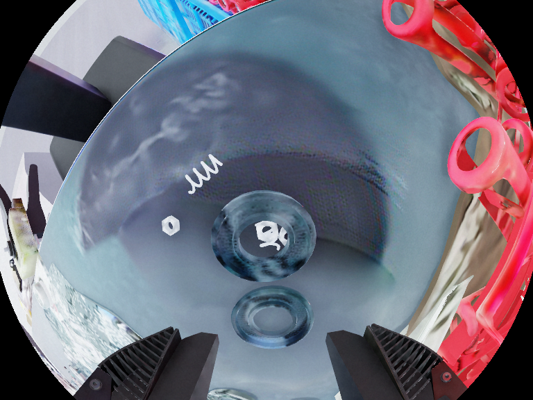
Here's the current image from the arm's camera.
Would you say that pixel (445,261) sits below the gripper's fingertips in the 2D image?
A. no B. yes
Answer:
A
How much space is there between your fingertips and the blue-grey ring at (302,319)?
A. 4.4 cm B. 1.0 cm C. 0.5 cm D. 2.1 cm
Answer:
D
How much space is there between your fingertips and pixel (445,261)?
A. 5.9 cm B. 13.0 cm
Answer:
B
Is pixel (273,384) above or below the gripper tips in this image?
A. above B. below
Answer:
B
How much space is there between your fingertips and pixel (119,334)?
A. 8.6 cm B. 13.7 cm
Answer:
B
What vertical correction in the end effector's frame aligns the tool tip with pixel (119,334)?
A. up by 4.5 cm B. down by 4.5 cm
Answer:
B
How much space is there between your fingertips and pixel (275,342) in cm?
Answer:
2.2 cm
